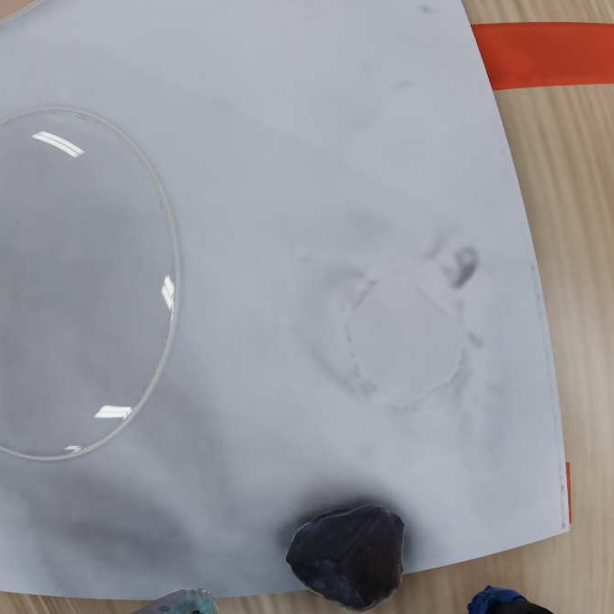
How much is the distance from pixel (x=268, y=464) to the dark gray mineral located at (x=347, y=574)? Tell me briefly.

3.2 cm or so.

At what distance from the camera does the dark gray mineral located at (x=347, y=574) appear? Tell me briefly.

Maybe 8.8 cm.

Does the empty clear dish located at (x=5, y=282) fall at a range of less than 5 cm from the camera?

no

Work out how far pixel (x=562, y=110) is from the empty clear dish located at (x=5, y=282). Tell me briefly.

It comes to 14.9 cm.

From where this photo was taken, how far away is pixel (x=528, y=290)? Tell me briefly.

I'd say 10.1 cm.

Guess how far pixel (x=562, y=110) is from the lens. Tell me briefly.

Its depth is about 10.1 cm.

